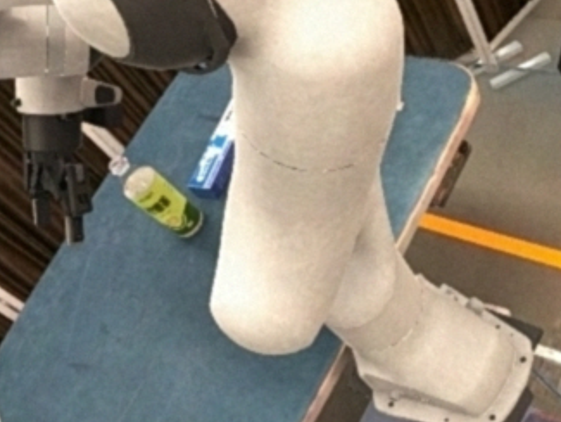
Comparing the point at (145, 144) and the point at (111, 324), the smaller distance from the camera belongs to the point at (111, 324).
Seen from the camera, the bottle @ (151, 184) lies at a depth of 108 cm.
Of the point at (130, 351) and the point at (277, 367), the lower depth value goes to the point at (277, 367).
